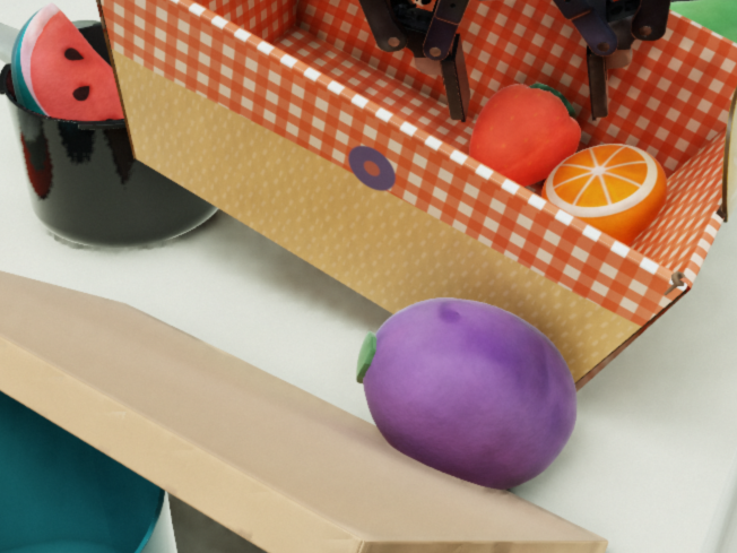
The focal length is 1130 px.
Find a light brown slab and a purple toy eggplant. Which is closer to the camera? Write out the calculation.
Light brown slab: at (276, 495), depth: about 26.1 cm
Purple toy eggplant: at (503, 397), depth: about 38.6 cm
Compare the depths: 26.1 < 38.6
Closer to the camera: light brown slab
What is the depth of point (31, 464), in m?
0.392
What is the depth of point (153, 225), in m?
0.574
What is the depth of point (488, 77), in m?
0.569
